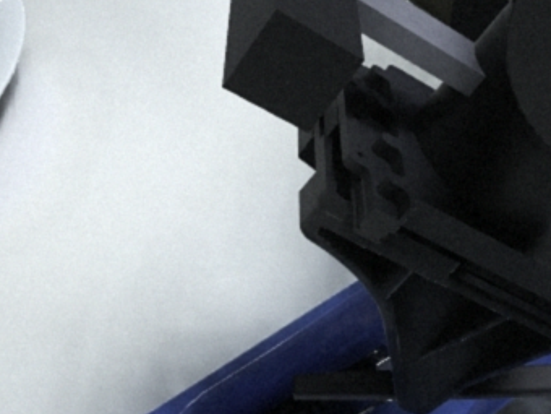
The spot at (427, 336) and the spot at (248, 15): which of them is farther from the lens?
spot at (427, 336)

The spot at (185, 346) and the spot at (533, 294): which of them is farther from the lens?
spot at (185, 346)

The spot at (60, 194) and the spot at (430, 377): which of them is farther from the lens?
spot at (60, 194)

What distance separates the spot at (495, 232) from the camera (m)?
0.283

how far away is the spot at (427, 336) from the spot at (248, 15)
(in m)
0.145

